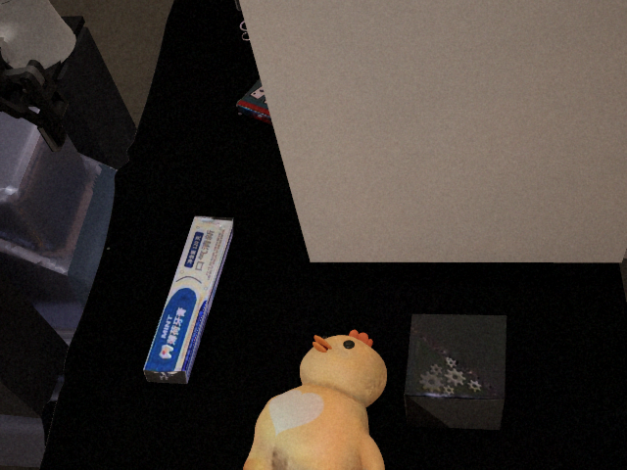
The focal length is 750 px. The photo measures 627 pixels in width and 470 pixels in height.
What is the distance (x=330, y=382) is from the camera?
82.1 centimetres

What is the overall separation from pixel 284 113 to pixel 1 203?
62.1cm

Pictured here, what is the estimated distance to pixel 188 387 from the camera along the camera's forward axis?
932 millimetres

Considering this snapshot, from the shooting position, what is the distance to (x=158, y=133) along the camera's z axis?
1.202 metres

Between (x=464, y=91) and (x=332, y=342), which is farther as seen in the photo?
(x=332, y=342)

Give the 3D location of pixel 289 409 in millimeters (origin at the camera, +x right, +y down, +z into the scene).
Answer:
(-26, 186, 794)

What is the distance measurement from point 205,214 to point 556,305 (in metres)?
0.503

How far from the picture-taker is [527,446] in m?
0.828

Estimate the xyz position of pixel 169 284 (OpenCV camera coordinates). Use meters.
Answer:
(-0.198, 0.068, 1.027)

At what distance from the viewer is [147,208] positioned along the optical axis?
3.653ft

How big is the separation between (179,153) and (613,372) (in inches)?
27.49

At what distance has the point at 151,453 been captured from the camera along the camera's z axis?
88.8 cm

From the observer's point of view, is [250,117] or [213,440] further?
[250,117]

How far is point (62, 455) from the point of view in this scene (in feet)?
2.963

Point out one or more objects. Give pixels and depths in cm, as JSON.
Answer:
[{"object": "dark grey box", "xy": [451, 373], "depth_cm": 79.8}]

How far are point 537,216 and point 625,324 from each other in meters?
0.196

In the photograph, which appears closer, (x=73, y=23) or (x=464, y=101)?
(x=464, y=101)

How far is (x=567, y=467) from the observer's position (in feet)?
2.654
